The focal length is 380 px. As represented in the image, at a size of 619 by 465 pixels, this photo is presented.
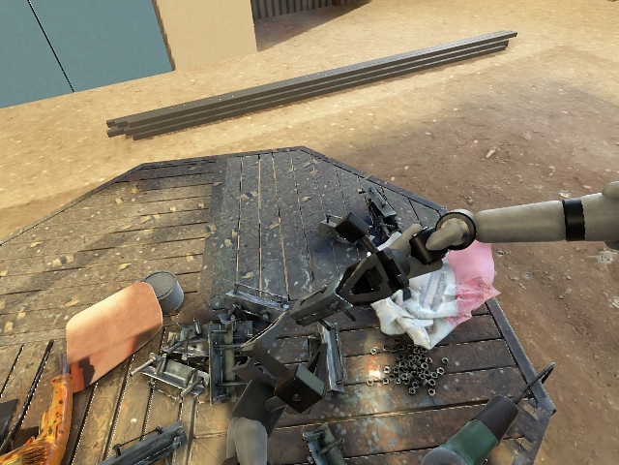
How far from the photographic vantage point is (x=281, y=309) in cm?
86.1

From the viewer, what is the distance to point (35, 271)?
3.355 feet

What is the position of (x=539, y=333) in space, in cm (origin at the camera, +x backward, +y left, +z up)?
(-153.3, -92.1, -40.5)

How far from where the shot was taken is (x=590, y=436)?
4.106 ft

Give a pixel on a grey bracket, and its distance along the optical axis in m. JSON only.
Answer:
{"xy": [322, 307], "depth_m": 0.573}

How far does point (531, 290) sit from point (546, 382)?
442mm

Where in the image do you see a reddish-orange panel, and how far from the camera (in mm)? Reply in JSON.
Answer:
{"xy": [136, 305], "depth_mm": 851}

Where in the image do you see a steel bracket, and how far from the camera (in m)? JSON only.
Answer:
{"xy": [182, 374], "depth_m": 0.786}

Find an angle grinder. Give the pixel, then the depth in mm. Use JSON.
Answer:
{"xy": [484, 424], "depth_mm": 647}

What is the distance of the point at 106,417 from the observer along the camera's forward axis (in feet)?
2.436

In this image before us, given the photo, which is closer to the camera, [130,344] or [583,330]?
[130,344]

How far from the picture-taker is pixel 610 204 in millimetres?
518

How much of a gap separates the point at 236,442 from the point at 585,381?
146.8 cm

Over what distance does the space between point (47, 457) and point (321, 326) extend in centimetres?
53.5

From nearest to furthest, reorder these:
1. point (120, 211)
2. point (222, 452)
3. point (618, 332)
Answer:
point (222, 452) → point (120, 211) → point (618, 332)

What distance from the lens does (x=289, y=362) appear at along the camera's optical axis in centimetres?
80.4

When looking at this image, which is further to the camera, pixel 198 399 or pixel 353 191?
pixel 353 191

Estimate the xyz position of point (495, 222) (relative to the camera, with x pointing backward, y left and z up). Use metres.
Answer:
(-0.591, -0.288, 0.016)

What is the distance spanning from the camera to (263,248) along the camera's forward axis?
3.414ft

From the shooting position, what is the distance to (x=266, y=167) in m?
1.312

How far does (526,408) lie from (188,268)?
2.669ft
